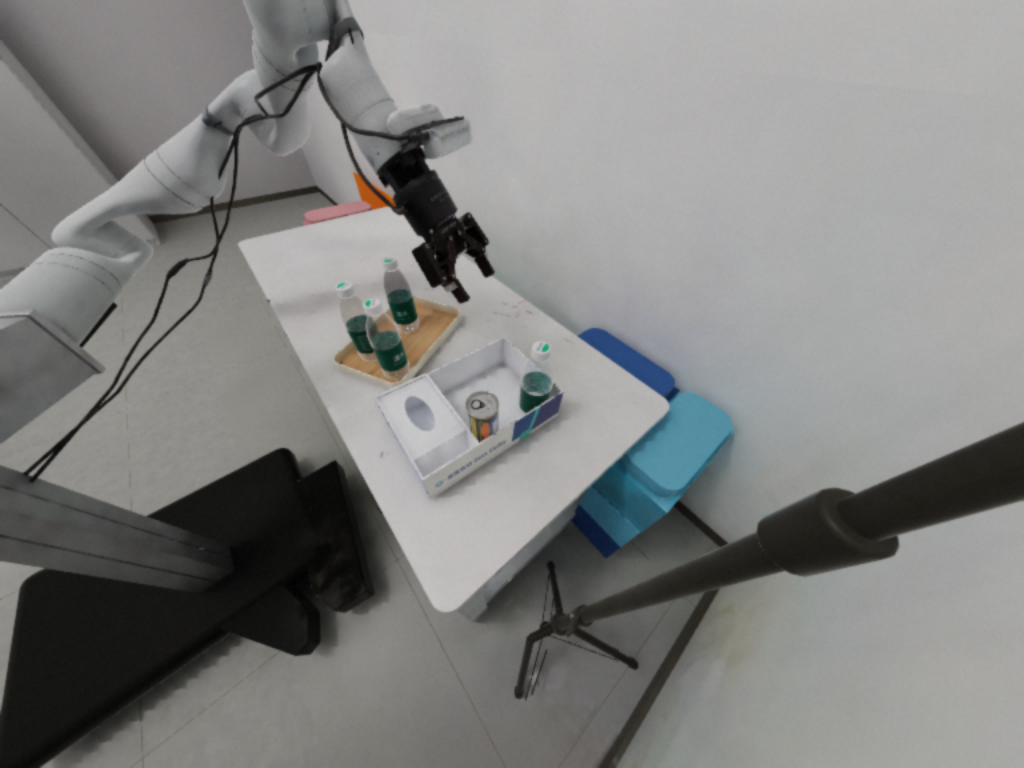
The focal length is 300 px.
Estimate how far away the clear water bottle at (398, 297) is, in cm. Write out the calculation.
Physical span ≈ 16.0 cm
Opposite edges: (392, 270), (408, 333)
Span in pixels = √((408 − 392)² + (333 − 270)²) = 65 px
Distance = focal length × physical span / span in pixels = 300 × 16.0 / 65 = 73.8 cm
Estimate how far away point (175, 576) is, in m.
0.683
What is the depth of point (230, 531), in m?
0.855
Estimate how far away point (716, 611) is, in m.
0.787
